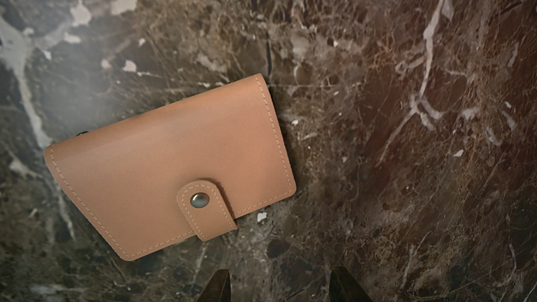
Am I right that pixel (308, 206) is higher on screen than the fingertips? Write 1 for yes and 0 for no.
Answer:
1.
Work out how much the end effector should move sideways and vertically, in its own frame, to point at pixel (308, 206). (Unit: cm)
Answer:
To line the gripper up with pixel (308, 206) in its own frame, it should move 2.5 cm to the right and 2.1 cm down.
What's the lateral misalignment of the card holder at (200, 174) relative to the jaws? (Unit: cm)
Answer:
3.8 cm to the left or so.
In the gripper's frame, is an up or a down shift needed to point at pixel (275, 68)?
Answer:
To aim directly at pixel (275, 68), the end effector must shift, in its own frame, up.
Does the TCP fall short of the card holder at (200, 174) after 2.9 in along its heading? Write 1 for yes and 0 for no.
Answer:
0
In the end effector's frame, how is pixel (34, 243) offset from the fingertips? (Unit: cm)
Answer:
It's 13.3 cm to the left, 1.7 cm down and 3.7 cm forward.
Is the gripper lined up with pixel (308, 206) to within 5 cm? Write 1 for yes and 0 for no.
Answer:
1
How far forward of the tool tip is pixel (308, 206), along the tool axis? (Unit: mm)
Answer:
Estimated 72 mm.
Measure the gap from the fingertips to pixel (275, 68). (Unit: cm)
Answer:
I estimate 10.5 cm.
